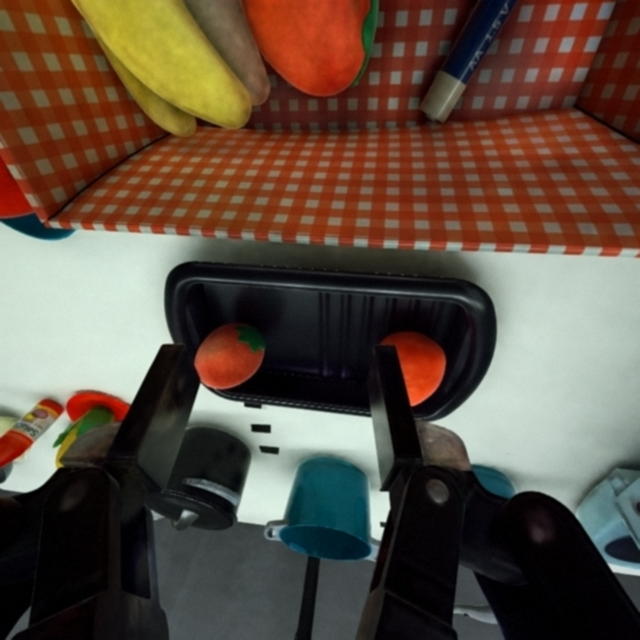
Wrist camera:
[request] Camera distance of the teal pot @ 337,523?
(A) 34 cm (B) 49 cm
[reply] (A) 34 cm
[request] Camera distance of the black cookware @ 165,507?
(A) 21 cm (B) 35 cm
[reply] (B) 35 cm
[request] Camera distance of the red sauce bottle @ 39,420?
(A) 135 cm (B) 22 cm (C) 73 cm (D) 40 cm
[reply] (D) 40 cm
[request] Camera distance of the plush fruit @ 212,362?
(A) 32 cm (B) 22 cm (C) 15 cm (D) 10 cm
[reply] (B) 22 cm
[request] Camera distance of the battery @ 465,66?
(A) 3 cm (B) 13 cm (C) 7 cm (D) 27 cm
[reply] (B) 13 cm
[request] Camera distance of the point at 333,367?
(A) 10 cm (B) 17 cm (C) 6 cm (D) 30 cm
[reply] (D) 30 cm
